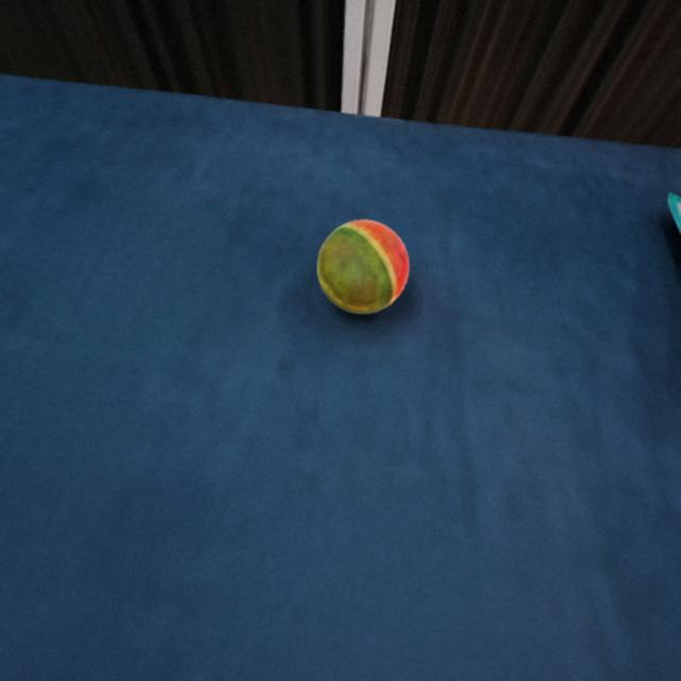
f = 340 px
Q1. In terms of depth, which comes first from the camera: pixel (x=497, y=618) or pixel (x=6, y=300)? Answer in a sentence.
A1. Comparing how far pixel (x=497, y=618) and pixel (x=6, y=300) are from the camera, the nearer is pixel (x=497, y=618).

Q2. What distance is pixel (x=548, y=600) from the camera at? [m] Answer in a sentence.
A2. Along the camera's viewing axis, pixel (x=548, y=600) is 0.128 meters out.

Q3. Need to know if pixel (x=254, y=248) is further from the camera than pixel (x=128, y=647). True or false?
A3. True.

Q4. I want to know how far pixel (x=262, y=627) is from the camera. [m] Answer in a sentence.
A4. The range from the camera to pixel (x=262, y=627) is 0.121 meters.

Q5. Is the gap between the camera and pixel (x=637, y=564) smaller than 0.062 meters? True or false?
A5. False.

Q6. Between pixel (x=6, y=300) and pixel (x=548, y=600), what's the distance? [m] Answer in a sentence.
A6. Taking depth into account, pixel (x=6, y=300) and pixel (x=548, y=600) are 0.294 meters apart.

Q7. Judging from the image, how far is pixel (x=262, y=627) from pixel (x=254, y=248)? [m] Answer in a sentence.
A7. The distance separating pixel (x=262, y=627) and pixel (x=254, y=248) is roughly 0.187 meters.

